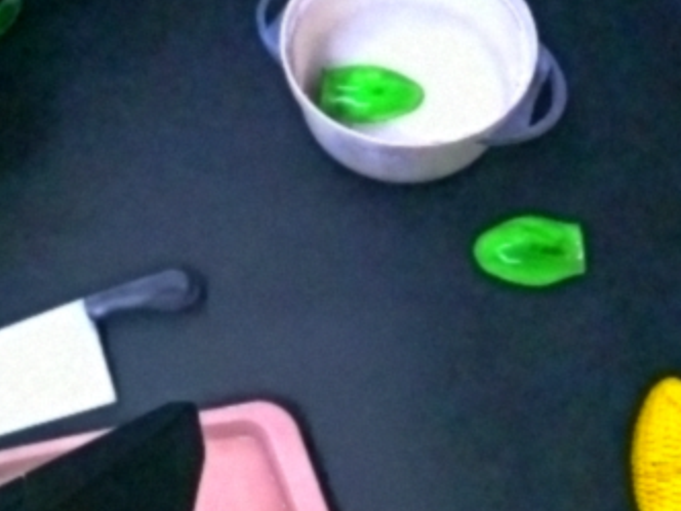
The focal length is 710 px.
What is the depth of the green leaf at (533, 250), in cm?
33.9
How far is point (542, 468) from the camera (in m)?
0.316
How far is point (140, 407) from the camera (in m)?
0.309
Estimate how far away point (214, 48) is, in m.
0.363
